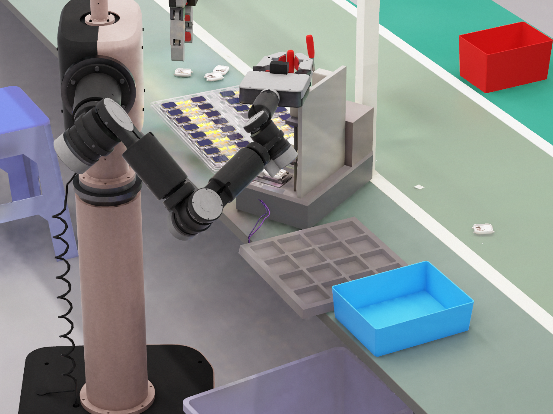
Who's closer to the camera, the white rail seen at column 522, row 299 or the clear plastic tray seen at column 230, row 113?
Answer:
the white rail
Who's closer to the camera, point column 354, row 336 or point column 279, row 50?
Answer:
point column 354, row 336
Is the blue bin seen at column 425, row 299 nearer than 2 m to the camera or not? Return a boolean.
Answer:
false
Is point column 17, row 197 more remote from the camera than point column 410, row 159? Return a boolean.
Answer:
true
